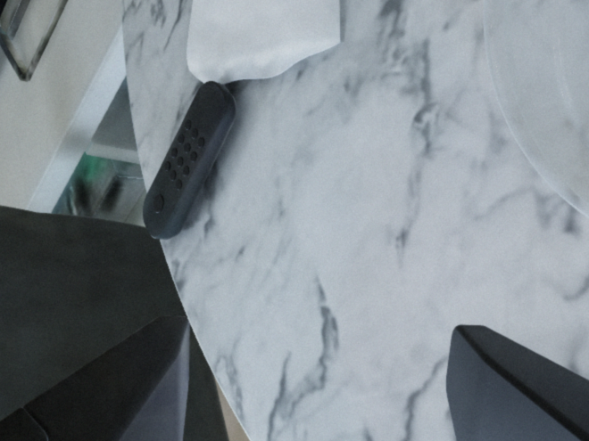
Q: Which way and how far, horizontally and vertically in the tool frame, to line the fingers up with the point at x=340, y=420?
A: 3.0 cm right / 16.8 cm down
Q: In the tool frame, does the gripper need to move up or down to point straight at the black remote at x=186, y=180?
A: down
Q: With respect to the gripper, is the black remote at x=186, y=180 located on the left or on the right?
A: left
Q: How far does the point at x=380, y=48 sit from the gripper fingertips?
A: approximately 30.7 cm
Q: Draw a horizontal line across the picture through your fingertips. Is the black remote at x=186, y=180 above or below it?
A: above
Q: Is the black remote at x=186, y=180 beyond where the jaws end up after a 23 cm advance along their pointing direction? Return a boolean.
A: true
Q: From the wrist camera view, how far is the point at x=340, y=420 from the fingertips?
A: approximately 29.2 cm
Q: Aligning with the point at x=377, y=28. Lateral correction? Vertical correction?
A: 5.1 cm right / 1.2 cm up
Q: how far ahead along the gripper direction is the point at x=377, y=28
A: approximately 30.9 cm
